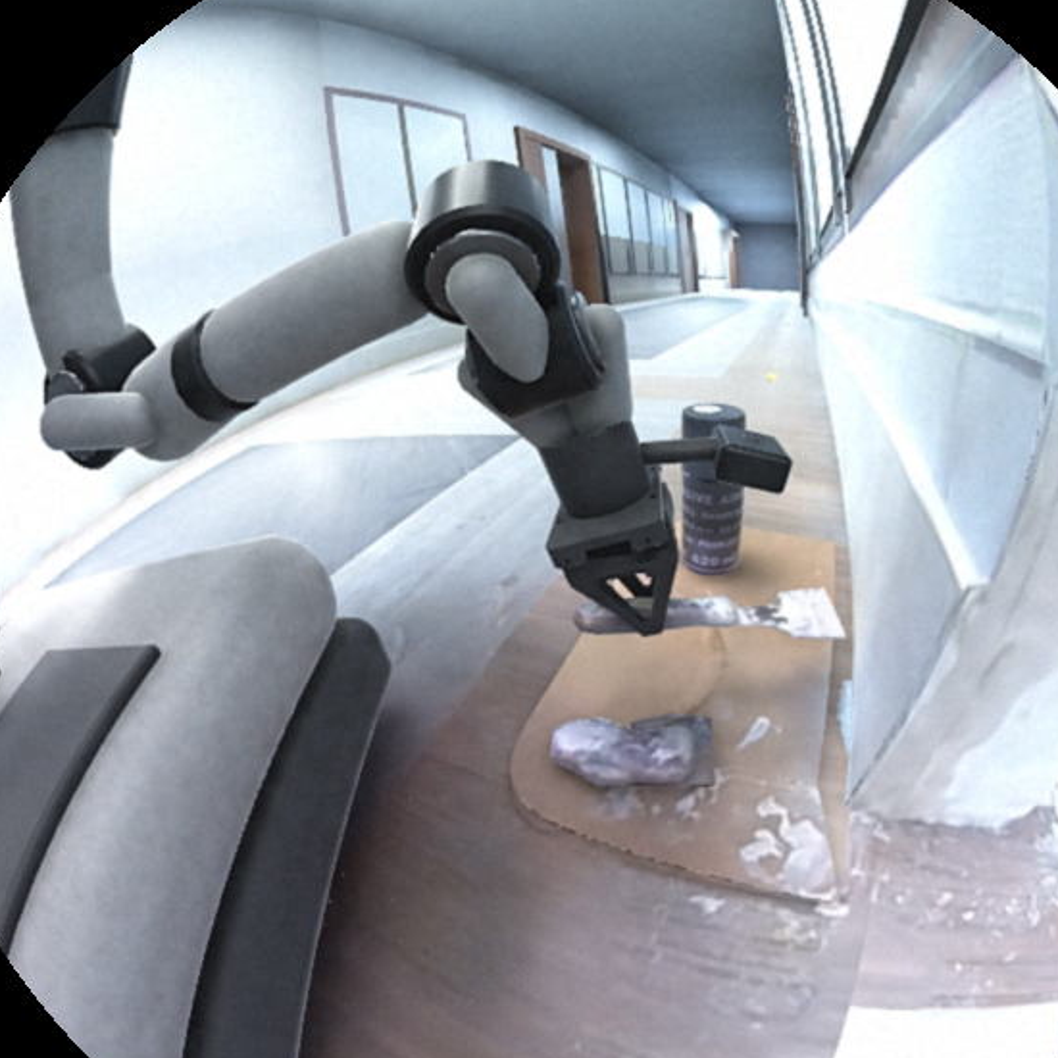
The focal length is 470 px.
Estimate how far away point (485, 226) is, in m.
0.138
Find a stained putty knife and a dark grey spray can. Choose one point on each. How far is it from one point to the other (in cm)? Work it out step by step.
Stained putty knife: at (705, 612), depth ~ 31.8 cm
Dark grey spray can: at (720, 501), depth ~ 42.4 cm
Gap across the image ~ 10.6 cm
Depth gap = 42.4 - 31.8 = 10.6 cm
Straight-line distance = sqrt(gap across the image**2 + depth gap**2) = sqrt(10.6**2 + 10.6**2) = 15.0 cm
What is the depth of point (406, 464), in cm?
90.4
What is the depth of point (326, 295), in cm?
15.7
